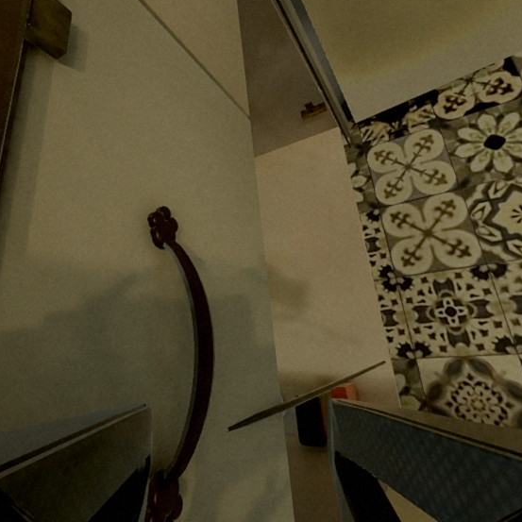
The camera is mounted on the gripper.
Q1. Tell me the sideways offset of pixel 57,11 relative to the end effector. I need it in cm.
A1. 7.1 cm to the left, more or less.

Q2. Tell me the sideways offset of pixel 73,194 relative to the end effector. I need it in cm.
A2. 6.2 cm to the left, more or less.

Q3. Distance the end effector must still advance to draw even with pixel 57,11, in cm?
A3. 5.4 cm from the fingertips.

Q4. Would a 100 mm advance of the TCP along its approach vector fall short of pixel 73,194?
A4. no

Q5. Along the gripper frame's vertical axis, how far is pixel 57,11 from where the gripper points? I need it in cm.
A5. It's 13.6 cm up in the gripper's frame.

